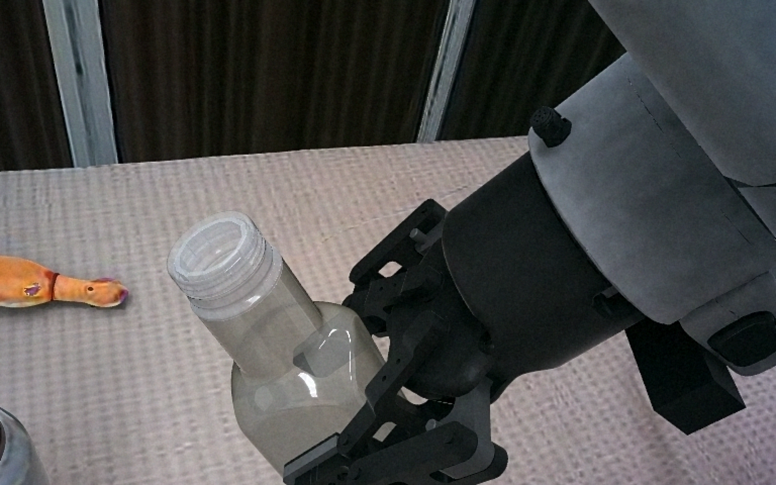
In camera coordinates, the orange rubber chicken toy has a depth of 542 mm.
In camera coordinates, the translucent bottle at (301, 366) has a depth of 292 mm.
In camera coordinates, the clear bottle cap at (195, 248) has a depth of 270 mm.
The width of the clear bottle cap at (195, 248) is 35 mm.
